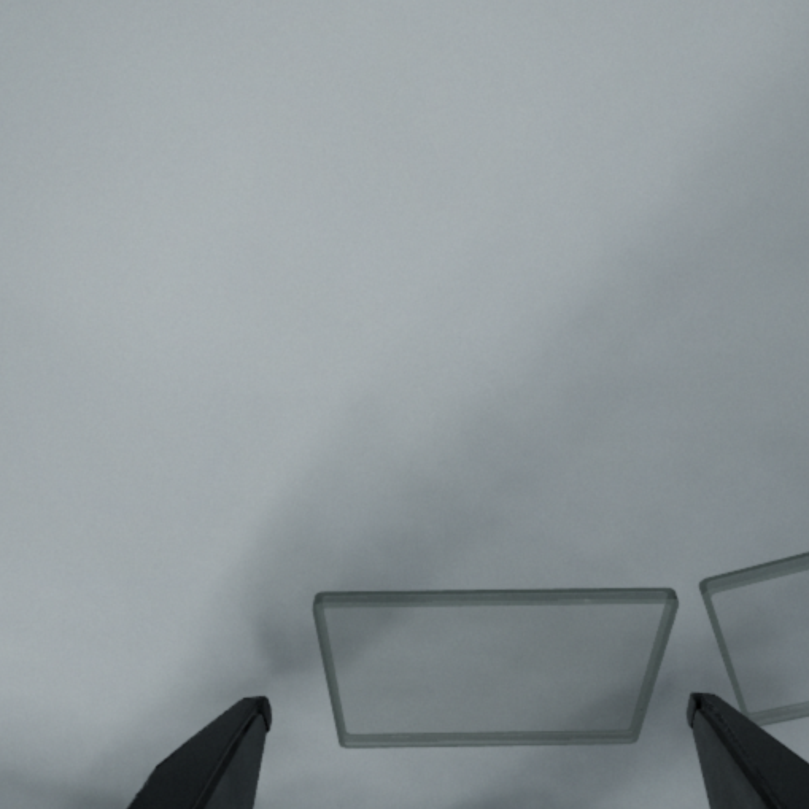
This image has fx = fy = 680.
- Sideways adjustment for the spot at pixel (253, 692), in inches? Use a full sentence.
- The left/right displacement of the spot at pixel (253, 692) relative to the tool tip is 1.4in left.
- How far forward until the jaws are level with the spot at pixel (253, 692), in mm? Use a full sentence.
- The remaining forward travel before the fingers are even with the spot at pixel (253, 692) is 7mm.
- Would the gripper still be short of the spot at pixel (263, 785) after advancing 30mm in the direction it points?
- no
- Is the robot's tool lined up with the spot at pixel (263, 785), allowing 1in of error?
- no
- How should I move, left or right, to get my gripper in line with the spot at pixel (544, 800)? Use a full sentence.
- Aligning the TCP with the spot at pixel (544, 800) requires a shift to the right.
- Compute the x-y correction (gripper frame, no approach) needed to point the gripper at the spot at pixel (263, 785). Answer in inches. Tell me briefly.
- It's 1.5in left and 1.4in down.
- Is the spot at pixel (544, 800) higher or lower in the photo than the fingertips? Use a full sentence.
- The spot at pixel (544, 800) is lower in the photo.
